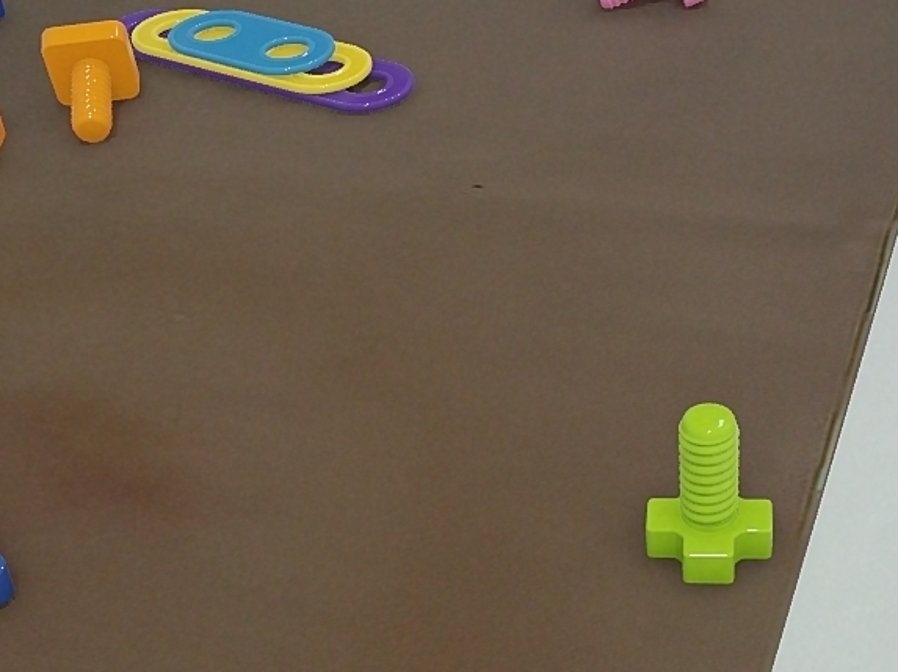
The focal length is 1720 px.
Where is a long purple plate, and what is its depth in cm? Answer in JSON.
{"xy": [400, 86], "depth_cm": 89.8}
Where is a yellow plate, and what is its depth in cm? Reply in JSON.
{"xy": [151, 28], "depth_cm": 96.7}
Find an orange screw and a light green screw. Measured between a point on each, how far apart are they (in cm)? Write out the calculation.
Orange screw: at (74, 69), depth ≈ 89.2 cm
Light green screw: at (687, 523), depth ≈ 59.7 cm
Gap in the image plane ≈ 36.8 cm
Depth gap = 89.2 - 59.7 = 29.5 cm
Straight-line distance = sqrt(gap in the image plane^2 + depth gap^2) = sqrt(36.8^2 + 29.5^2) = 47.2 cm
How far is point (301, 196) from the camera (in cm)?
82.5
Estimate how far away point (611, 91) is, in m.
0.886
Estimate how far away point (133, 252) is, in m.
0.796
